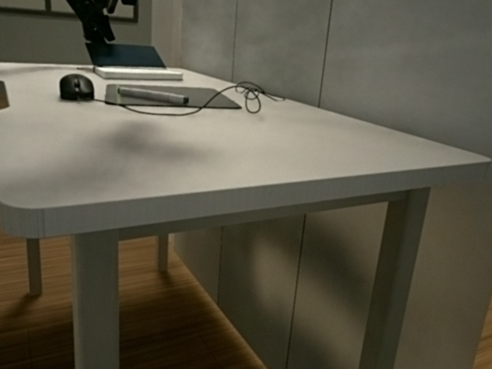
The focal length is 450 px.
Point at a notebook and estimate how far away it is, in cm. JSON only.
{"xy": [100, 53], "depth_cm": 131.1}
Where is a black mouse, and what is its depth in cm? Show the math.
Location: (71, 88)
Opposite edges: (59, 87), (93, 87)
Apparent size = 93 - 59 = 34 px
Actual size ~ 5.8 cm
Distance from the camera = focal length * actual size / apparent size = 450 * 5.8 / 34 = 76.8 cm
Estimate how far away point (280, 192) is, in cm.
44.6
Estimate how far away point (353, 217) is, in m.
0.883
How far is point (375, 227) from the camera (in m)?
0.834
